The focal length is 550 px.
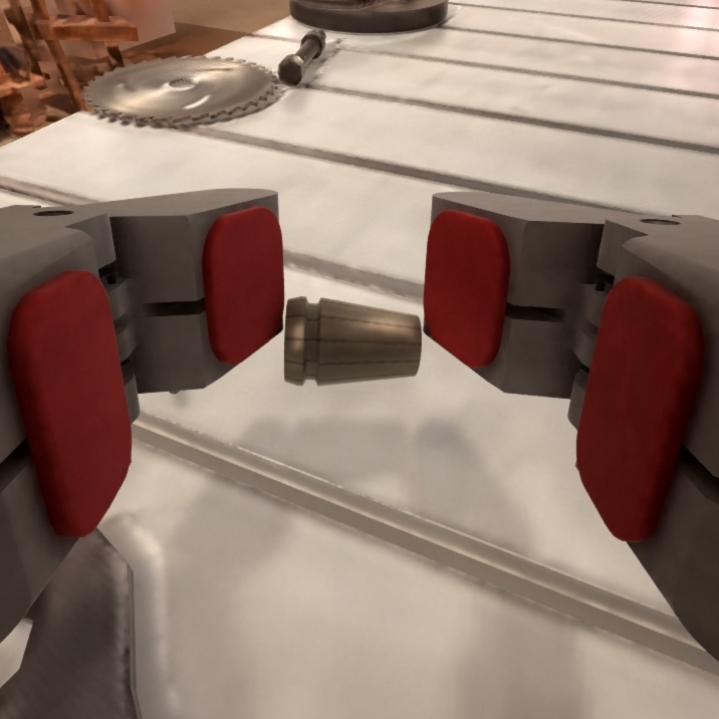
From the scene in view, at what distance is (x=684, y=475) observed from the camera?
0.191ft

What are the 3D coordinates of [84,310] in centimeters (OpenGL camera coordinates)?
(-3.3, 0.6, -6.5)

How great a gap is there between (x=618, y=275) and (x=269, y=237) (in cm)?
7.4

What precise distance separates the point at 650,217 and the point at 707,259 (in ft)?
0.11

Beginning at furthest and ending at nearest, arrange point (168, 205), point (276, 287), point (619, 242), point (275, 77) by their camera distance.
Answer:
point (275, 77), point (276, 287), point (168, 205), point (619, 242)

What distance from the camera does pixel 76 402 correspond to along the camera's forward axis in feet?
0.21

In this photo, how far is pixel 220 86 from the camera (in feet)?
1.10

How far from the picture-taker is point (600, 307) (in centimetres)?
9.2

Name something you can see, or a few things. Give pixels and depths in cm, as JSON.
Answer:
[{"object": "dark round disc", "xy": [394, 18], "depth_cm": 43.7}, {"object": "dark bolt", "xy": [294, 75], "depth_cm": 34.3}, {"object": "small collet", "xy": [395, 341], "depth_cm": 13.3}, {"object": "silver saw blade", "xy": [234, 80], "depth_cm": 34.3}]

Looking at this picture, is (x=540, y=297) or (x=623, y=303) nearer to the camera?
(x=623, y=303)

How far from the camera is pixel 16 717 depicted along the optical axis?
0.10 meters

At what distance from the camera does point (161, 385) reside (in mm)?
107

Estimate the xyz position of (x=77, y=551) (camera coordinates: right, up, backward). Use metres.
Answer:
(-0.061, -0.042, -0.117)

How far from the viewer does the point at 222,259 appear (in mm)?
104

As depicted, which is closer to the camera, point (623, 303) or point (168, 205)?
point (623, 303)

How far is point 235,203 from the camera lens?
0.365ft

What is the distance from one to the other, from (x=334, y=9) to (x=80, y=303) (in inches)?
18.27

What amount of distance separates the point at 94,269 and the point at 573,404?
83 mm
